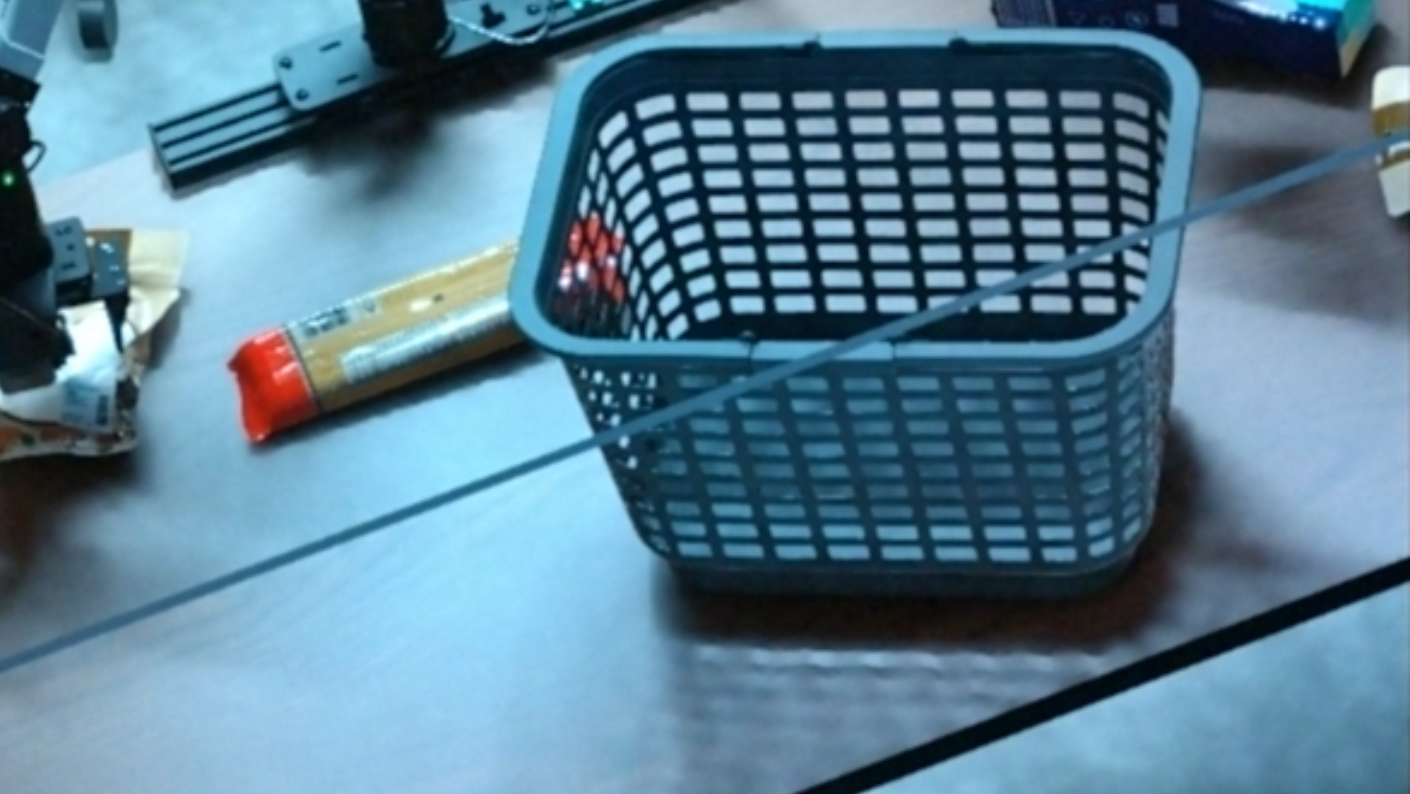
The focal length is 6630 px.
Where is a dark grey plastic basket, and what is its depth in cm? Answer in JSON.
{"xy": [1028, 54], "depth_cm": 442.1}
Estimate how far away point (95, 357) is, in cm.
471.6
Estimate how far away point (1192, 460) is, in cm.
451.1
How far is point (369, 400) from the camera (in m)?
4.690
